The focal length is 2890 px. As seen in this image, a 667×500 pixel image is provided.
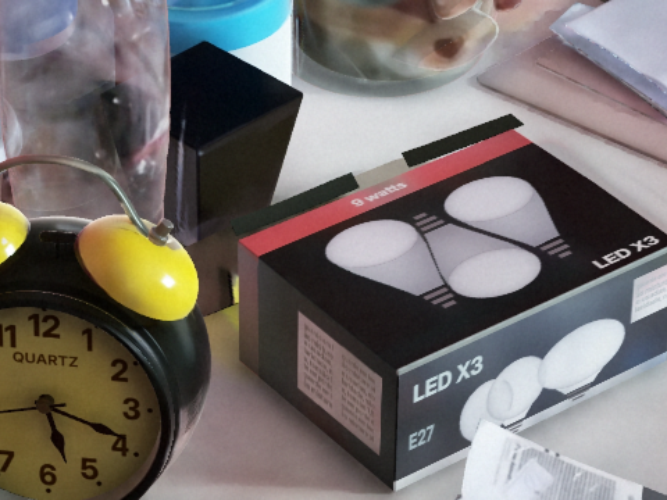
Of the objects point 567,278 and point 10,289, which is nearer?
point 10,289

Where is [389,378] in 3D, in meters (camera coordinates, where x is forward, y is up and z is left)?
(1.146, -0.051, -0.022)

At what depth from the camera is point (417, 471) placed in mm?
1178

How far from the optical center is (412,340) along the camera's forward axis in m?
1.155

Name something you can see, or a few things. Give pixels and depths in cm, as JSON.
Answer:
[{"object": "pink tray", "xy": [556, 67], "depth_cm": 143.9}, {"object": "black light bulb box", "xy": [495, 278], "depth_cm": 119.0}]

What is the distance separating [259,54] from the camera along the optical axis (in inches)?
53.54

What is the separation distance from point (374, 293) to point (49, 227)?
0.476ft

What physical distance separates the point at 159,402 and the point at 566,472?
0.166 metres

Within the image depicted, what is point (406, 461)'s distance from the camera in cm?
117.0

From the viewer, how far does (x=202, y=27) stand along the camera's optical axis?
4.384ft

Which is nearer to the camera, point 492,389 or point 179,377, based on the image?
point 179,377

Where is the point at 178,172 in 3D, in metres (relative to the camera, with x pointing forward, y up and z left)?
(1.283, 0.034, 0.069)

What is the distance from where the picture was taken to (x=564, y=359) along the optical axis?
1.202 metres

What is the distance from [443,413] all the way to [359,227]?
9.6cm

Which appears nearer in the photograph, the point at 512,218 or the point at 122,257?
the point at 122,257

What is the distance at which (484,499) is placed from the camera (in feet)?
3.662

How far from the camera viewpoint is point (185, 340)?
3.648 feet

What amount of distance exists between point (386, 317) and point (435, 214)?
0.076m
